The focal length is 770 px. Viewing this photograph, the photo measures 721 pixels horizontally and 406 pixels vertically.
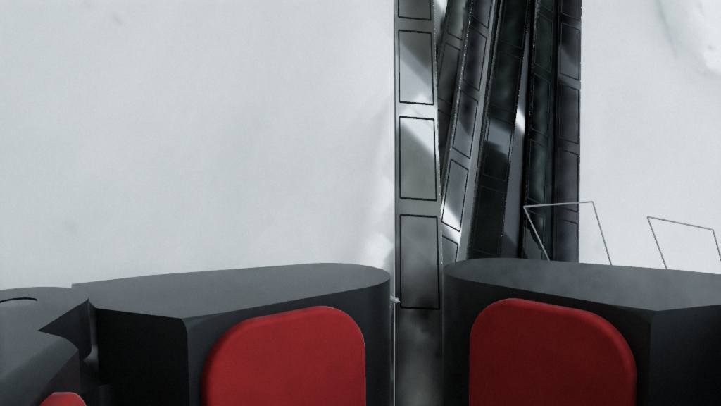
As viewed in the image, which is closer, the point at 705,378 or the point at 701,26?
the point at 705,378

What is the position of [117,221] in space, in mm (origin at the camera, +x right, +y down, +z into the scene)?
(-61, 5, 193)

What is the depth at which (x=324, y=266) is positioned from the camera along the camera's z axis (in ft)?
0.501

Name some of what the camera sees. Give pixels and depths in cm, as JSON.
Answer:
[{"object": "grey strip", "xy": [454, 173], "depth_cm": 23.3}]

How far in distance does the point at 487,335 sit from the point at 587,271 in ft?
0.086

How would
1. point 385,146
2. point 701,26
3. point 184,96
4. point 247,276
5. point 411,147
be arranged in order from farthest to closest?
point 701,26
point 385,146
point 184,96
point 411,147
point 247,276

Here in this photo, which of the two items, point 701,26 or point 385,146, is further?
point 701,26

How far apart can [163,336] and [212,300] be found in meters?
0.012

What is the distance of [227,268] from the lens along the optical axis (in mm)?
201

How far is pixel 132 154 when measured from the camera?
0.199 metres

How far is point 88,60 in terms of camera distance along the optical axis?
20.1cm

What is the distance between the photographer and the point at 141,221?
195mm

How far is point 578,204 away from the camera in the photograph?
25.3 centimetres

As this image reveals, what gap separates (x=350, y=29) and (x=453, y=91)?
37 millimetres

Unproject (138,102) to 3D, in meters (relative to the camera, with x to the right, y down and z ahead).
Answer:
(-0.058, -0.026, 0.204)

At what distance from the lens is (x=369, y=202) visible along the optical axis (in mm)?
224

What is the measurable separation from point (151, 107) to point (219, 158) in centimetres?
2.2

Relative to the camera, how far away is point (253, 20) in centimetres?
22.6
